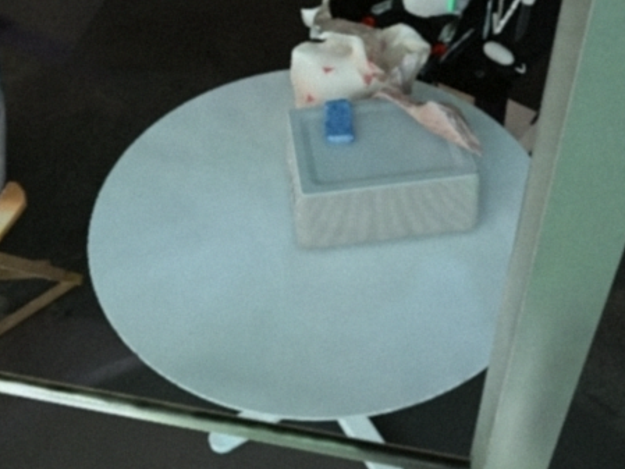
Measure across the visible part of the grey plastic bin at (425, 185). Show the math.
True size: about 37.9 cm
Edge pixels: (288, 180), (473, 158)
Apparent size = sqrt((473 - 288)^2 + (180 - 158)^2) = 186 px
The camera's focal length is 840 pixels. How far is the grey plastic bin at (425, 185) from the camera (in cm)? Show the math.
Depth = focal length * true size / apparent size = 840 * 37.9 / 186 = 171.2 cm
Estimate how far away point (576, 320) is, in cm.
72.4
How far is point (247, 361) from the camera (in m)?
1.595
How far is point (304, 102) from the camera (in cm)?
198.4
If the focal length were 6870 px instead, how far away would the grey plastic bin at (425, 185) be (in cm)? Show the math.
Depth = focal length * true size / apparent size = 6870 * 37.9 / 186 = 1399.9 cm
